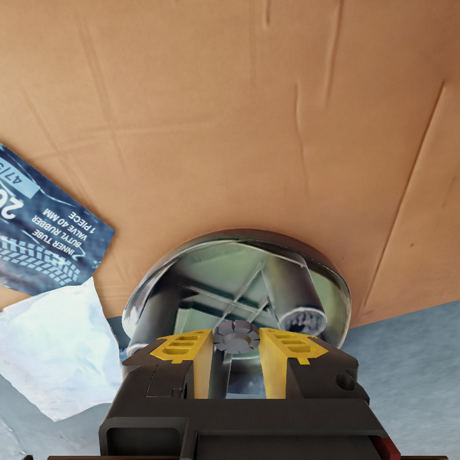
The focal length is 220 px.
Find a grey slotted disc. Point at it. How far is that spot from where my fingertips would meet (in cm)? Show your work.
Where the fingertips would meet: at (236, 339), depth ~ 14.2 cm
Grey slotted disc: at (239, 335), depth ~ 13.3 cm
Ahead = object depth - fingertip depth = 13.3 - 14.2 = -0.9 cm
Right of the fingertips ~ 0.2 cm
Down from the fingertips ~ -0.7 cm
Straight-line distance = sqrt(ahead**2 + right**2 + down**2) = sqrt((-0.9)**2 + 0.2**2 + (-0.7)**2) = 1.2 cm
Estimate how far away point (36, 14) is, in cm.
18.0
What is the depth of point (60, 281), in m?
0.317
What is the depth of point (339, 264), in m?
0.328
